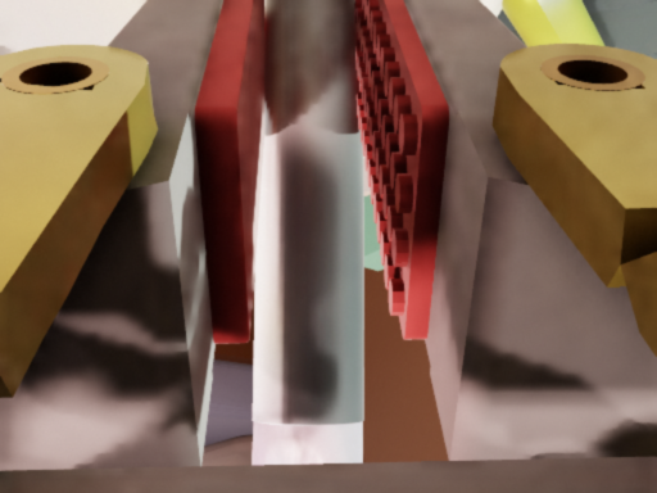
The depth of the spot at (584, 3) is 21.3 centimetres.
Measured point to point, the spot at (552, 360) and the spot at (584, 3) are 18.5 centimetres apart.
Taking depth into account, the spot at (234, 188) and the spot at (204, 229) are 0.4 centimetres apart.
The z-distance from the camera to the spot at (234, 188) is 5.8 centimetres.
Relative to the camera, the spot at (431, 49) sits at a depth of 6.5 centimetres.
